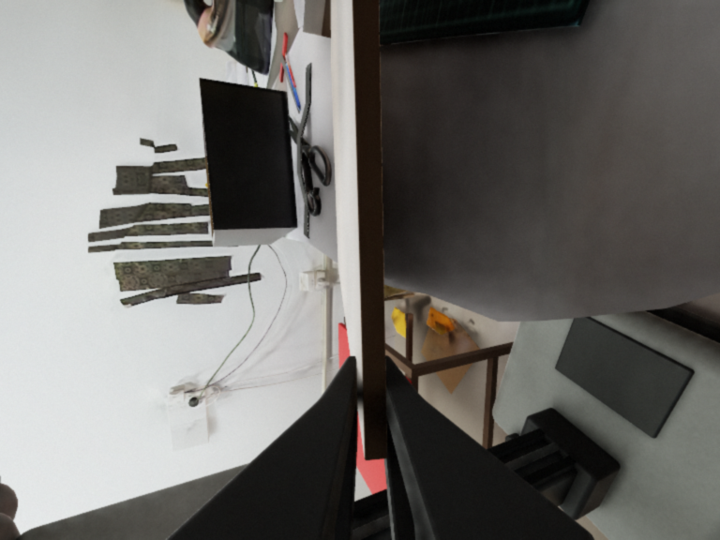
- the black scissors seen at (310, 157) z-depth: 19.7 inches
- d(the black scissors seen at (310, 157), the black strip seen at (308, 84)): 4.3 inches
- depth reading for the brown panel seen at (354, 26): 2.9 inches
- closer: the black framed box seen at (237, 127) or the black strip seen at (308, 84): the black strip
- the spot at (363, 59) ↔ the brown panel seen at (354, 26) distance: 0.3 inches
